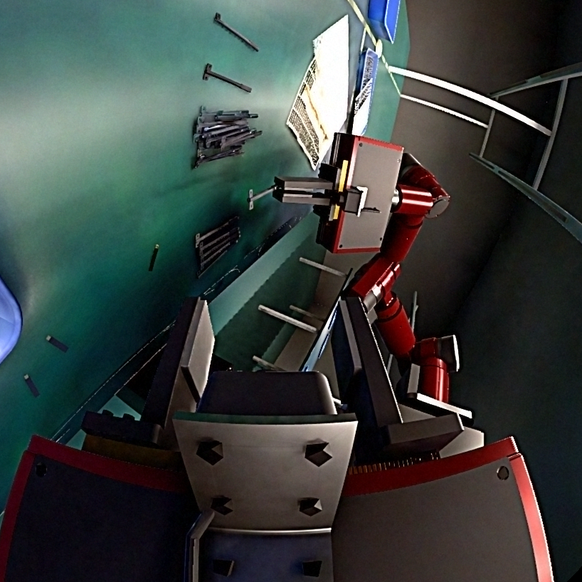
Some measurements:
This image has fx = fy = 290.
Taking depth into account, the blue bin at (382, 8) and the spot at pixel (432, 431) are 1.008 m apart.
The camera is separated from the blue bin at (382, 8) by 0.521 m.
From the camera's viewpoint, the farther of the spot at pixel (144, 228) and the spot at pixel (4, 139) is the spot at pixel (144, 228).
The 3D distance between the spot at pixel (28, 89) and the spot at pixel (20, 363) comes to 0.197 m.
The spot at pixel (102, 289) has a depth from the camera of 0.219 m.
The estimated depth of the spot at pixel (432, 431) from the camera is 0.070 m.
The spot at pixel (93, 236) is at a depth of 0.190 m.
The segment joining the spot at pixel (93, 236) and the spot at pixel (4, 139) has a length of 0.111 m.
